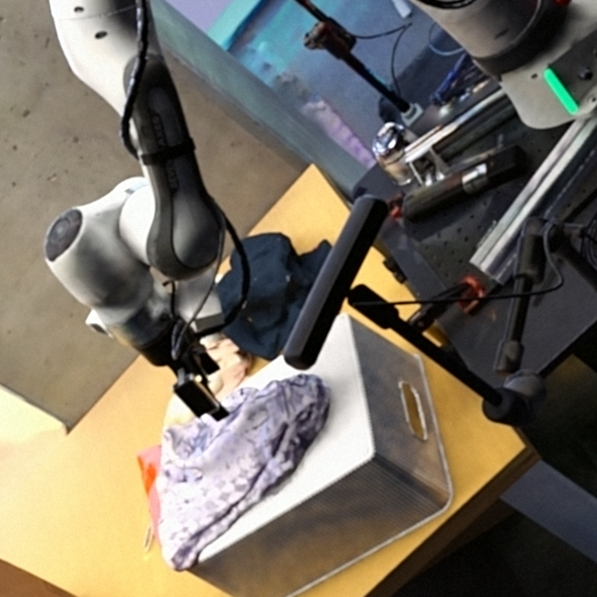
how much farther is point (2, 521) compared to the patterned clothing near (225, 468)
[metres] Answer in JSON. -> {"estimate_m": 0.82}
What's the distance to point (513, 127) from the camera position? [metres] Answer in JSON. -> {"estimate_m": 1.68}
What distance is the rectangular container near (350, 480) from the camera at? [metres] Answer in JSON. -> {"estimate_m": 1.48}
What depth would a depth sensor at the camera report for point (555, 292)? [metres] Answer in JSON. -> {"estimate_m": 1.47}
What's the straight distance from point (561, 72) over to the rectangular container near (350, 480)? [metres] Answer in JSON. -> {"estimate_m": 0.59}
